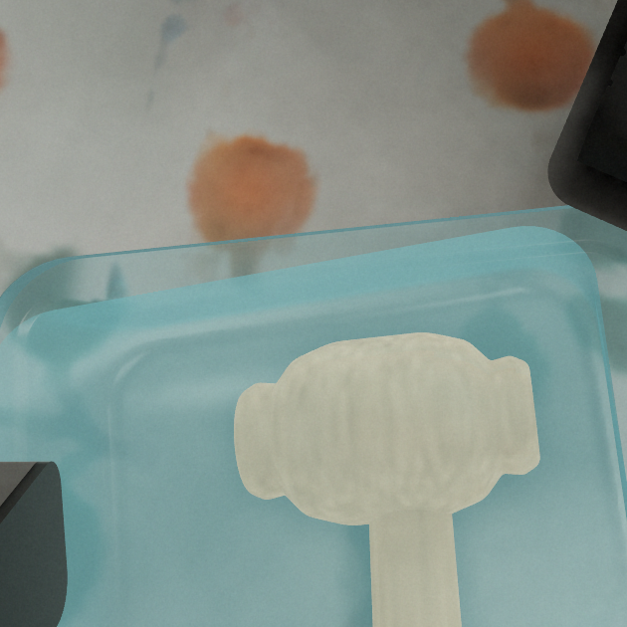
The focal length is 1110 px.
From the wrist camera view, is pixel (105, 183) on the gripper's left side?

yes

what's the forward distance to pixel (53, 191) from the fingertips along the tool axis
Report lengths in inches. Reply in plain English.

The remaining forward travel before the fingers are even with pixel (53, 191) is 3.3 inches.

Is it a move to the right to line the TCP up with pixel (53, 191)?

no

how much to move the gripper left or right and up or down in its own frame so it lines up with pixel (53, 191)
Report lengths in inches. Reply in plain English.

To center pixel (53, 191) on the tool axis, the gripper moves 2.7 inches to the left and 1.2 inches up.

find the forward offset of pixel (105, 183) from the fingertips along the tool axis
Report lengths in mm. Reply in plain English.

Along the tool axis, pixel (105, 183) sits beyond the tool tip by 84 millimetres.

